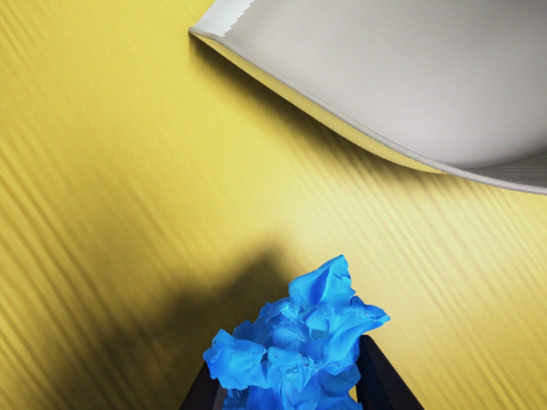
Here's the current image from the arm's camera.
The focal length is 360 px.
Q1. From the camera's viewpoint, is the point at (203, 36) closer in than the crumpled bright blue paper at pixel (327, 326)?
A1. no

Q2. Not the pixel distance, the real one: how far is the point at (363, 32) from the crumpled bright blue paper at pixel (327, 326)?
A2. about 11.0 cm

Q3. I'd like the distance from the camera to the point at (498, 38).
A3. about 14.0 cm

Q4. For the log: distance between the point at (203, 36) and the point at (437, 14)?
A4. about 9.0 cm

Q5. I'm wondering how far the point at (498, 38) is from the point at (435, 92).
A5. about 3.3 cm

Q6. depth from camera for the point at (279, 309)
A6. about 9.5 cm

